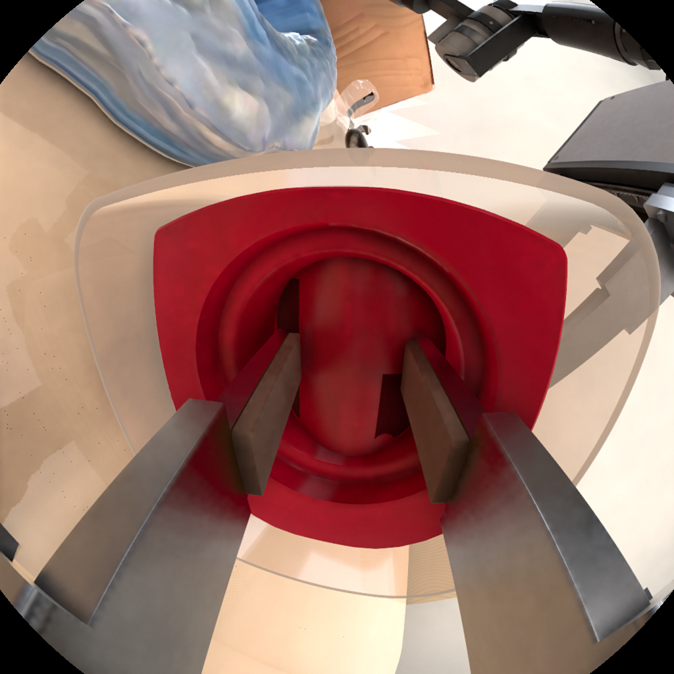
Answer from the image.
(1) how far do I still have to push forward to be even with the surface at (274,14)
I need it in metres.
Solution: ~0.135 m.
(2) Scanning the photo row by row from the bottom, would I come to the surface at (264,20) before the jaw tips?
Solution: No.
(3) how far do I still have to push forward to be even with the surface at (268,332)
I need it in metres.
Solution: ~0.013 m.
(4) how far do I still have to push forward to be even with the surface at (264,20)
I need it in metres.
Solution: ~0.059 m.
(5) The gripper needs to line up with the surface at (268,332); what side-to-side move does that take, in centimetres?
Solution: Left: 2.8 cm.
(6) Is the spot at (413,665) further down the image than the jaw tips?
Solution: Yes.
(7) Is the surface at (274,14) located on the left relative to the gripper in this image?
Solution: Yes.
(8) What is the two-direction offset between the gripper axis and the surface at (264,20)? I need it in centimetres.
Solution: Left: 4.6 cm, up: 16.7 cm.
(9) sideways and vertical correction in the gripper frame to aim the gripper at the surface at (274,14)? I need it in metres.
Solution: Left: 0.063 m, up: 0.247 m.
